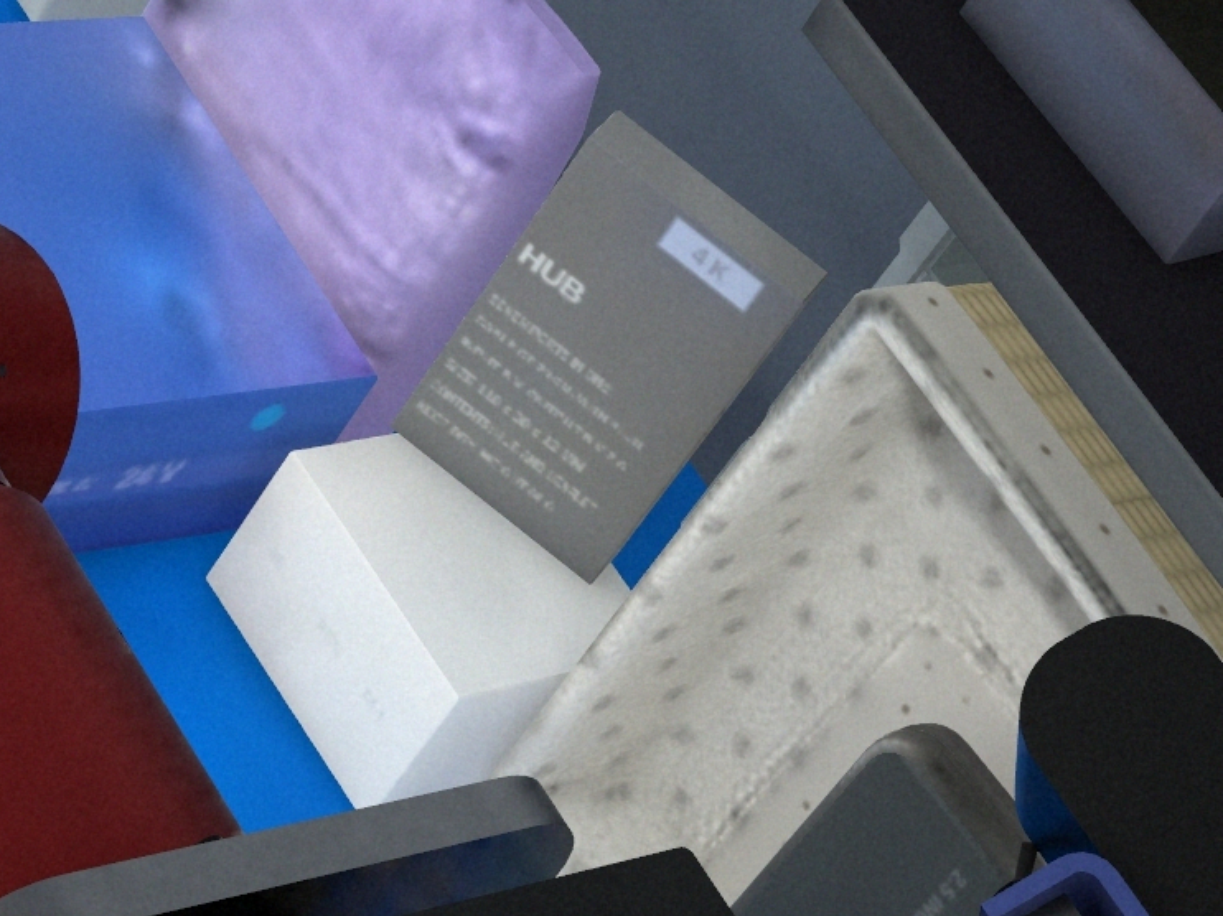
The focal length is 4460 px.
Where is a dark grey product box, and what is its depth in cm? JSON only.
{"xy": [663, 327], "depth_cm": 193.0}
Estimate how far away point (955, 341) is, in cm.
179.3
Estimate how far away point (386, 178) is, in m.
2.034
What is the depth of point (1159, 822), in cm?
87.1
